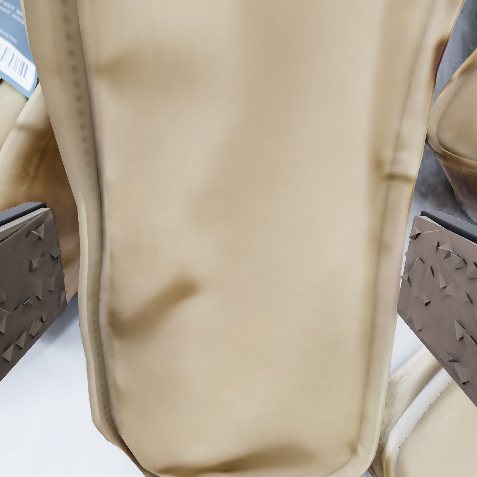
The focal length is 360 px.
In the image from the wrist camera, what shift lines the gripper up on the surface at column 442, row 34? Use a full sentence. Along its own axes, the gripper should go toward the surface at column 442, row 34 by 4.9 centimeters right and 5.0 centimeters up.
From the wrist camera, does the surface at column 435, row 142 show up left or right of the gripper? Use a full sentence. To grasp the surface at column 435, row 142, the jaws have to slide right.
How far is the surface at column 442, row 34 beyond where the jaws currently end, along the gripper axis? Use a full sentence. Looking down the gripper's axis, the fingertips are behind the surface at column 442, row 34 by 1.7 centimeters.
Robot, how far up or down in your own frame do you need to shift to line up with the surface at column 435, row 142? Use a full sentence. The gripper's vertical error to the surface at column 435, row 142, expressed in its own frame, is 2.3 centimeters up.
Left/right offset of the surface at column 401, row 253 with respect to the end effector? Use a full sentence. With respect to the gripper tips, the lateral displacement of the surface at column 401, row 253 is 4.6 centimeters right.
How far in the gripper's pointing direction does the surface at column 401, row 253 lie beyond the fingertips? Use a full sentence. The approach-axis offset between the TCP and the surface at column 401, row 253 is 1.4 centimeters.
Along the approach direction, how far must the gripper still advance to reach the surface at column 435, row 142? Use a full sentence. For the fingertips to be even with the surface at column 435, row 142, the arm must advance 7.6 centimeters.
